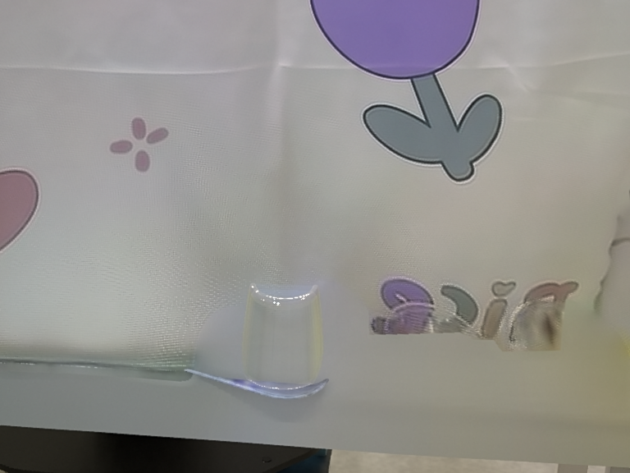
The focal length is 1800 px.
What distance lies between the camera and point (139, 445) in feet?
7.79

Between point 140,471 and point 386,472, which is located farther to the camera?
point 386,472

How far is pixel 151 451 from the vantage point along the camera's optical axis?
2.36 m

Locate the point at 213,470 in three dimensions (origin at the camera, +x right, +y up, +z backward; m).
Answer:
(-0.131, -0.302, -2.332)

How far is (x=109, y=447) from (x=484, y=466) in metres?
0.69

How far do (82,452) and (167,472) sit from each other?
0.397 ft

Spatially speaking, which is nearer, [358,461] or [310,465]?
[310,465]

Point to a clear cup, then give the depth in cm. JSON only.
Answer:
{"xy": [276, 317], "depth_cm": 161.0}

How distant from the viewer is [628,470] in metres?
1.67

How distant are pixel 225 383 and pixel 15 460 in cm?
78.0

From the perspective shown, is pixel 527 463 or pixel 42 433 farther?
pixel 527 463

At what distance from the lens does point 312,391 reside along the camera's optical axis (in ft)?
5.34

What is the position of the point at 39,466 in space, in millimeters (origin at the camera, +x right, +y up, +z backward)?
(-356, -297, -2326)

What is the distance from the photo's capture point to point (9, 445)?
7.756ft

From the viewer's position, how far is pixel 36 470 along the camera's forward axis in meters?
2.32

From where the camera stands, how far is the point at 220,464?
2.34 metres

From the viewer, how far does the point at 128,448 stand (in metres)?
2.37

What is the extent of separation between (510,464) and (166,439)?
0.66 meters
